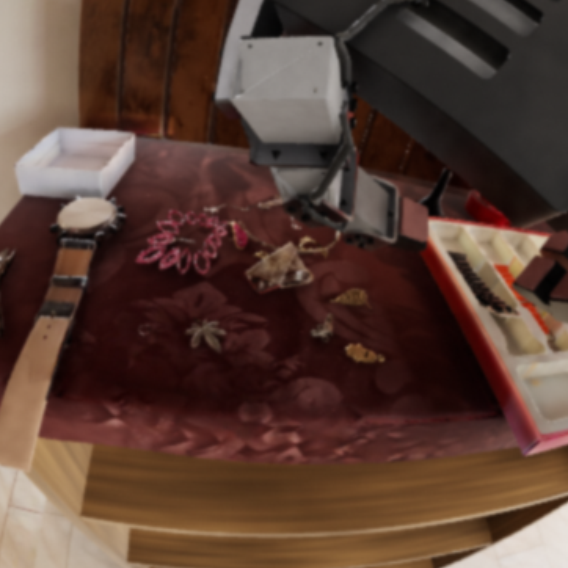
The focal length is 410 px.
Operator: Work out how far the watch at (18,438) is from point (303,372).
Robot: about 15.5 cm
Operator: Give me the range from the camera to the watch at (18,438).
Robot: about 15.3 cm
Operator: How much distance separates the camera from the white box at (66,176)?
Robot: about 29.7 cm
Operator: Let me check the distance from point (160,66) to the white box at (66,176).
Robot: about 16.6 cm
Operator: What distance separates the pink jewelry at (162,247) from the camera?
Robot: about 27.4 cm
